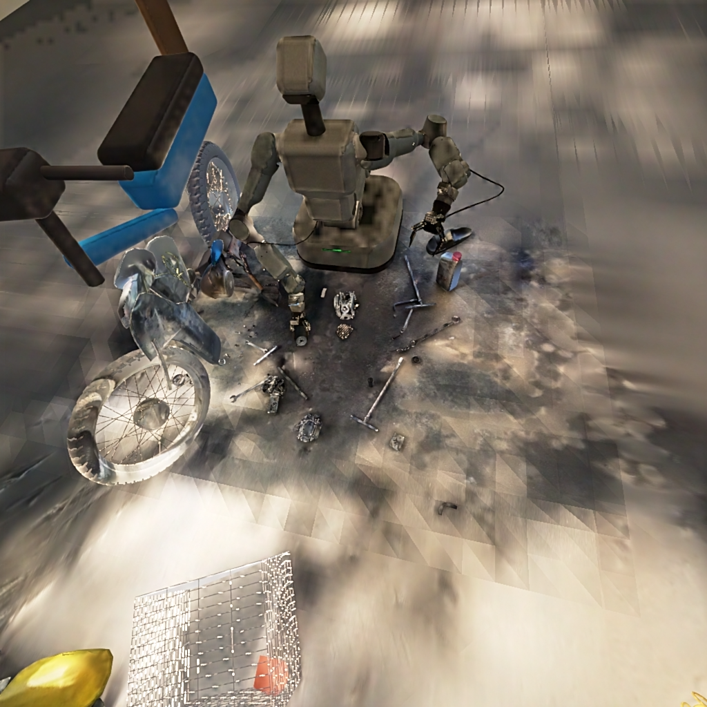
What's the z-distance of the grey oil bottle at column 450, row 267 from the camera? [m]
1.66 metres
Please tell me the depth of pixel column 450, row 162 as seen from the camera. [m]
1.23 metres
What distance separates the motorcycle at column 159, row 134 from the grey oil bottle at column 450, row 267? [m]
1.37 metres
